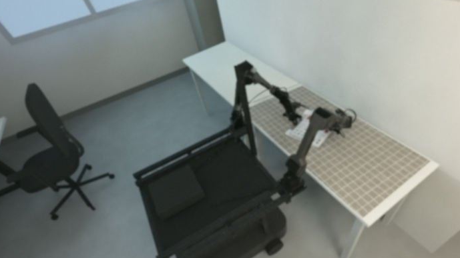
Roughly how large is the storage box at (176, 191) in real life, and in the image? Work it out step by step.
Actual size ≈ 26.1 cm
Edge pixels: (154, 203), (197, 180)
Size in pixels = sqrt((197 - 154)^2 + (203 - 180)^2) = 49 px
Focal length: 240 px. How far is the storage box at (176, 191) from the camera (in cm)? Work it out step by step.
Depth = focal length * actual size / size in pixels = 240 * 26.1 / 49 = 127.8 cm
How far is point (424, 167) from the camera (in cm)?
129.5
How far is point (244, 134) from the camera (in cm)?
164.7
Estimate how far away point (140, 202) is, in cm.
230.3
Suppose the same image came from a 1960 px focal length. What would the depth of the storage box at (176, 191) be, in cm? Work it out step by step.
Depth = focal length * actual size / size in pixels = 1960 * 26.1 / 49 = 1044.0 cm
